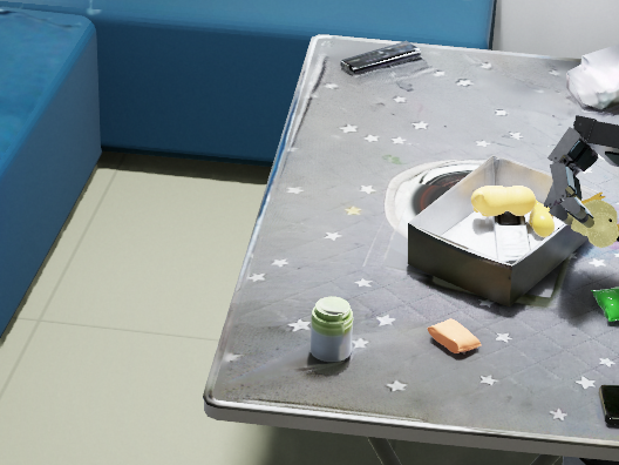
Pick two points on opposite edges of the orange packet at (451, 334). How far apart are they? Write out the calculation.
Physical size ≈ 6.1 cm
Edges: (437, 324), (471, 349)
Size in the image = √((471 − 437)² + (349 − 324)²) = 42 px
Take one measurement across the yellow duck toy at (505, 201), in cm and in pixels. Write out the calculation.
Physical size ≈ 9.9 cm
Edges: (471, 201), (535, 201)
Size in the image = 535 − 471 = 64 px
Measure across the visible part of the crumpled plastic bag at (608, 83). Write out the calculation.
Physical size ≈ 10.6 cm
Edges: (598, 50), (616, 106)
Size in the image = √((616 − 598)² + (106 − 50)²) = 59 px
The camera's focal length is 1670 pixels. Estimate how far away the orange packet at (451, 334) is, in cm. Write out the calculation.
Depth = focal length × physical size / size in the image = 1670 × 6.1 / 42 = 242.5 cm
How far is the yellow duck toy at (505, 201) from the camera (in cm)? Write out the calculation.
Depth = focal length × physical size / size in the image = 1670 × 9.9 / 64 = 258.3 cm
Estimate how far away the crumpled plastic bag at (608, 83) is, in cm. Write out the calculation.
Depth = focal length × physical size / size in the image = 1670 × 10.6 / 59 = 300.0 cm
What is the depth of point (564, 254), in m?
2.501
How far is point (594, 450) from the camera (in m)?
2.138
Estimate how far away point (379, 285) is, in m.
2.421
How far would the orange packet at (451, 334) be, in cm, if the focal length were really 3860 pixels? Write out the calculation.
Depth = focal length × physical size / size in the image = 3860 × 6.1 / 42 = 560.6 cm
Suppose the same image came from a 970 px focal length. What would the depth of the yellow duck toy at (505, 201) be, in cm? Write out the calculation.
Depth = focal length × physical size / size in the image = 970 × 9.9 / 64 = 150.0 cm
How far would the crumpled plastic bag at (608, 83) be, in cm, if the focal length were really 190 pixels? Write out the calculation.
Depth = focal length × physical size / size in the image = 190 × 10.6 / 59 = 34.1 cm
